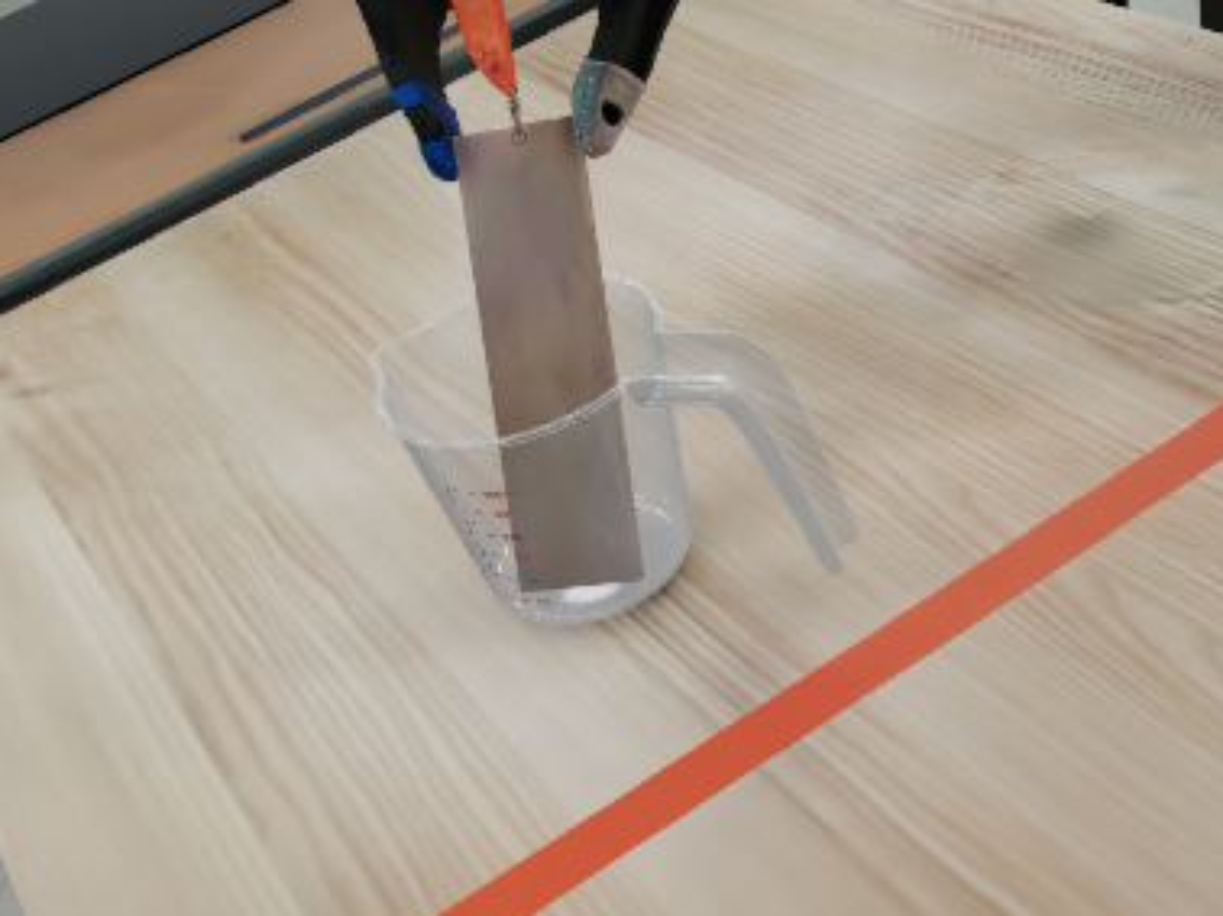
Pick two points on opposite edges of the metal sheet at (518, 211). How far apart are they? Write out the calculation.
Physical span ≈ 4.3 cm
Opposite edges: (466, 220), (591, 201)
Apparent span = √((591 − 466)² + (220 − 201)²) = 126 px
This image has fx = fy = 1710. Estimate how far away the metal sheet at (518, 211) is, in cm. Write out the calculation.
Depth = focal length × physical span / apparent span = 1710 × 4.3 / 126 = 58.4 cm
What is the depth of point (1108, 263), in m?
0.64
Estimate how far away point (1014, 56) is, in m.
0.79
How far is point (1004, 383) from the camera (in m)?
0.60
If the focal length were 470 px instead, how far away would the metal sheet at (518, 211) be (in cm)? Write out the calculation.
Depth = focal length × physical span / apparent span = 470 × 4.3 / 126 = 16.0 cm
